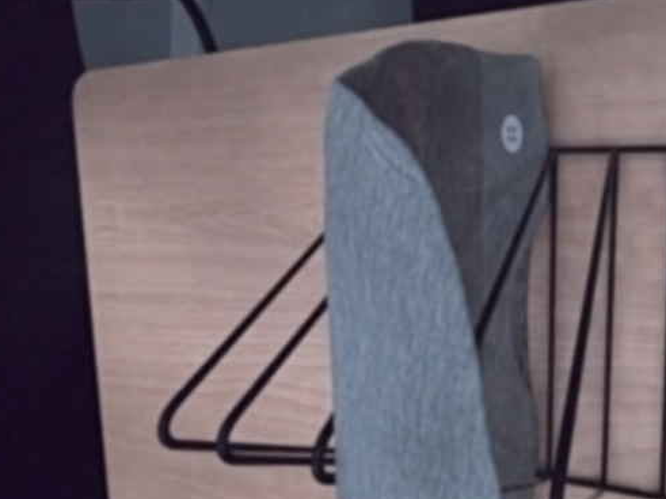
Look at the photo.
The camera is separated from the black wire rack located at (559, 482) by 11.3 centimeters.
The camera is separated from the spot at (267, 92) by 36.6 centimeters.
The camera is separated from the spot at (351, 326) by 13.3 centimeters.
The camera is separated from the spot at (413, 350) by 11.1 centimeters.
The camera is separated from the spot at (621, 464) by 26.3 centimeters.
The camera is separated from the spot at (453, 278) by 10.3 centimeters.
